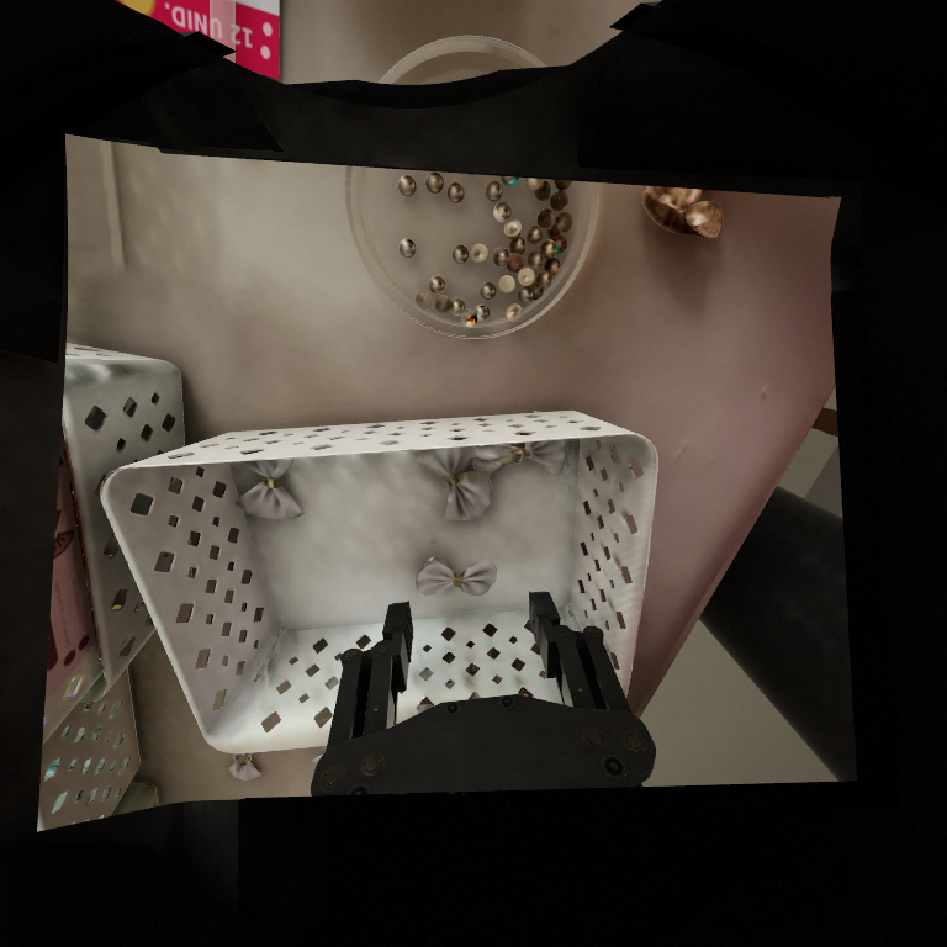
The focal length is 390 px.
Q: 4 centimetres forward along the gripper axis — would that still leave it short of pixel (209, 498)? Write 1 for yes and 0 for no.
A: 0
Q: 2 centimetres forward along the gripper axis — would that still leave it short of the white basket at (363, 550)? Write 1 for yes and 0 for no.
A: 1
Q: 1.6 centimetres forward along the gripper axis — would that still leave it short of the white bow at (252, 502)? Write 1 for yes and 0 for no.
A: 1
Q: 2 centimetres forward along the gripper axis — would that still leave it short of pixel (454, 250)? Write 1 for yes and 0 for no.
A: 1
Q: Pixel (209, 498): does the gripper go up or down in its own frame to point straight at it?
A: up
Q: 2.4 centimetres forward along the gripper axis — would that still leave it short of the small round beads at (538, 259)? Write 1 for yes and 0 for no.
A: 1
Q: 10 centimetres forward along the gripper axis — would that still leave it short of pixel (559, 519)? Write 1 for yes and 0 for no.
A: 0
